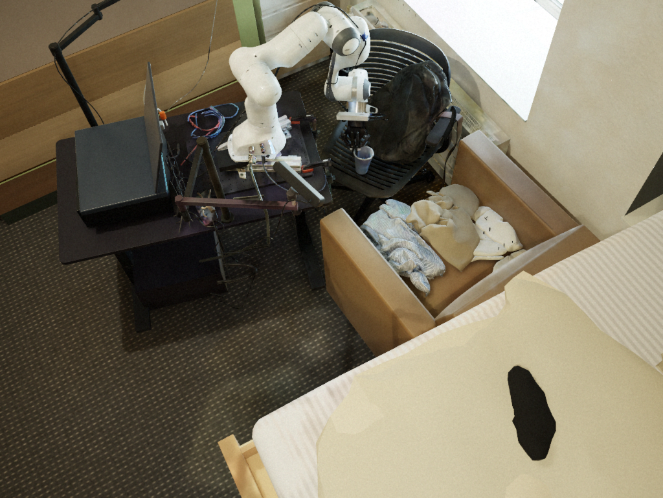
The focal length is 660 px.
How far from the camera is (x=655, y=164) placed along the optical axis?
2.07 meters

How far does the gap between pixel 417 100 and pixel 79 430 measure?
1935 millimetres

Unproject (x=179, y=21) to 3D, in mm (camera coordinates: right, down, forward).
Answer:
(-682, -1020, 2945)

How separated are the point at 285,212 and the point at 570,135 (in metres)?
1.07

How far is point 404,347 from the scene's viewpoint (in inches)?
64.62

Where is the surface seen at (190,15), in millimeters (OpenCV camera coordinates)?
(-634, -1048, 2952)

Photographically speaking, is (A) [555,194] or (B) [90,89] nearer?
(A) [555,194]

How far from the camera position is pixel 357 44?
224.0 cm

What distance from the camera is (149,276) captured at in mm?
2892

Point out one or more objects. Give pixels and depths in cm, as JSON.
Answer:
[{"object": "white cloth", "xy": [505, 234], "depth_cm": 260.2}, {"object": "open laptop", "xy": [123, 177], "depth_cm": 237.7}]

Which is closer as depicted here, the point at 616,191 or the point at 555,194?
the point at 616,191

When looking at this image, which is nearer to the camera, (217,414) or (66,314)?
(217,414)

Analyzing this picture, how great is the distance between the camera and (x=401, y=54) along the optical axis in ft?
9.00

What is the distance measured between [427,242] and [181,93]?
1483mm

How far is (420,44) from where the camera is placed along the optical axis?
267.8cm

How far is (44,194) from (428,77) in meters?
1.99

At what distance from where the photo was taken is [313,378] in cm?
280.4

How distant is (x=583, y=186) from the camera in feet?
8.03
